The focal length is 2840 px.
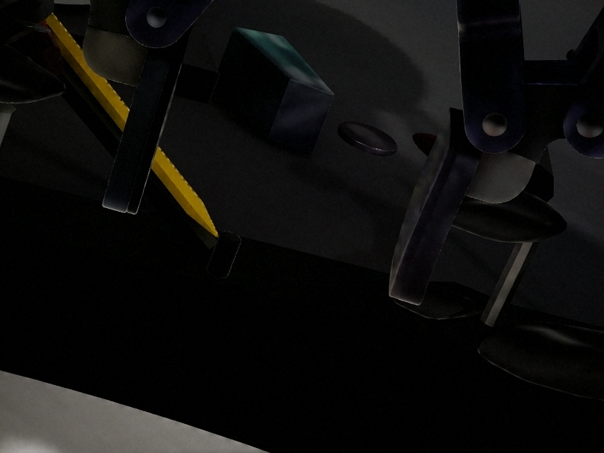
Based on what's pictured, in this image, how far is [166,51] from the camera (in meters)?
0.563

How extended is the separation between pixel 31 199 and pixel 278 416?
0.216m

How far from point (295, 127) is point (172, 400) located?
0.133 metres

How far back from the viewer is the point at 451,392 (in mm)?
1176

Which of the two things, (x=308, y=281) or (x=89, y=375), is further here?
(x=89, y=375)

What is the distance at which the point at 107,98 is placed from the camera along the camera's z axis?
99.8 cm

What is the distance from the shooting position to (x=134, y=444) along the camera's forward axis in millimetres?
966

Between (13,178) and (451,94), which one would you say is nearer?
(13,178)

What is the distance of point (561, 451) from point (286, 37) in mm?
213

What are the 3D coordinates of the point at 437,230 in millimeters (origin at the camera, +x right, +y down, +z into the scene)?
(27, 1, 570)

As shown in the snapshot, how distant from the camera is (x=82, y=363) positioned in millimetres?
1139

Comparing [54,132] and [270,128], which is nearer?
[54,132]

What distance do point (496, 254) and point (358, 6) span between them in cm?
25.1

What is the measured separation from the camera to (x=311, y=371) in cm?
115.9

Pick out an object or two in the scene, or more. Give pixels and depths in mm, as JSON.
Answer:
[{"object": "box", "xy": [260, 63], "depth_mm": 1108}]

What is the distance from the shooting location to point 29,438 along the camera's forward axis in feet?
3.095

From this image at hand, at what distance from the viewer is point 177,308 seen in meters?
1.136

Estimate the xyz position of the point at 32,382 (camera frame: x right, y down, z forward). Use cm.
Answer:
(-9.3, 5.4, 98.0)
